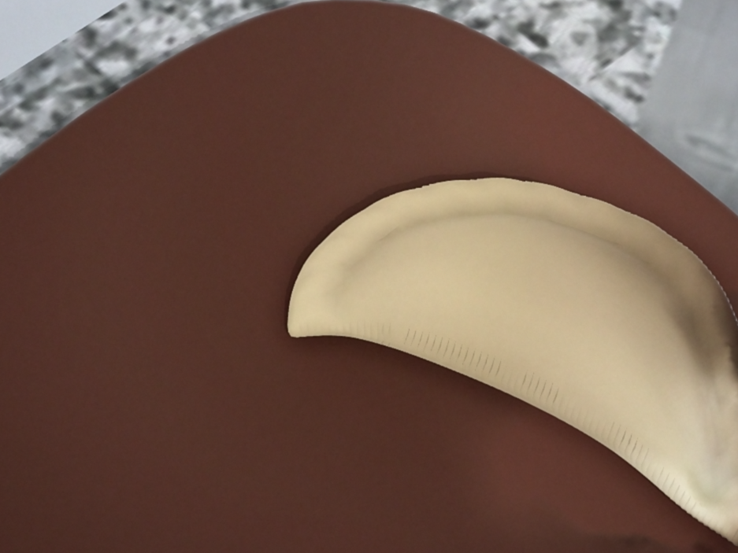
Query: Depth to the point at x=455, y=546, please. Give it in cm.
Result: Estimated at 52.3 cm.
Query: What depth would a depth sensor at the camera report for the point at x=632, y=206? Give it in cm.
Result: Approximately 57.1 cm.
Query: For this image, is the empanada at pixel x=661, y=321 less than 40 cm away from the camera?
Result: No
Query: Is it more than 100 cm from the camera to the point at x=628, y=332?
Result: No
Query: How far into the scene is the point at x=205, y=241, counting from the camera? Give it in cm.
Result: It's roughly 56.3 cm from the lens.
